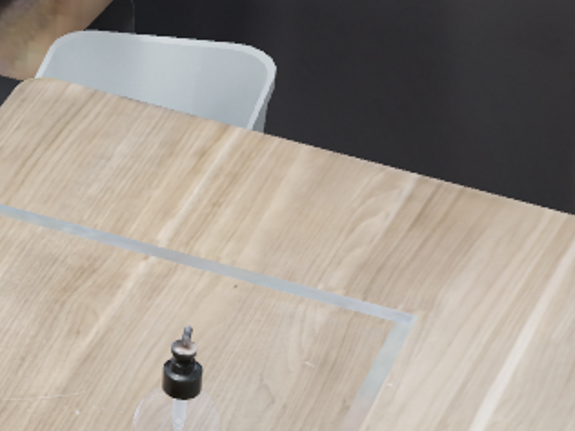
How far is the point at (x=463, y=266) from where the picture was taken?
3.69 metres
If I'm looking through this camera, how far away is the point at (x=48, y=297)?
3.61 metres
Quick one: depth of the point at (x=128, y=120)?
3.84 metres
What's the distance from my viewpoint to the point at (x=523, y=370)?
3.57 metres
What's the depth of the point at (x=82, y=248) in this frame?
3.67 metres
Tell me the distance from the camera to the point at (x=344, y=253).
3.69 metres
